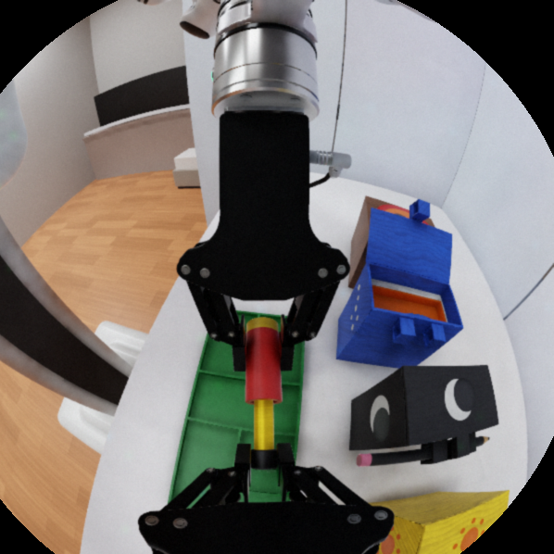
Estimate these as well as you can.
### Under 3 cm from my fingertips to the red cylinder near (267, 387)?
No.

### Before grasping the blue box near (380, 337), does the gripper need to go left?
No.

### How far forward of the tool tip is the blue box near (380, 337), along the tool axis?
6.7 cm.

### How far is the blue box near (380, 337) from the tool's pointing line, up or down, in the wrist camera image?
Up: 6.1 cm.

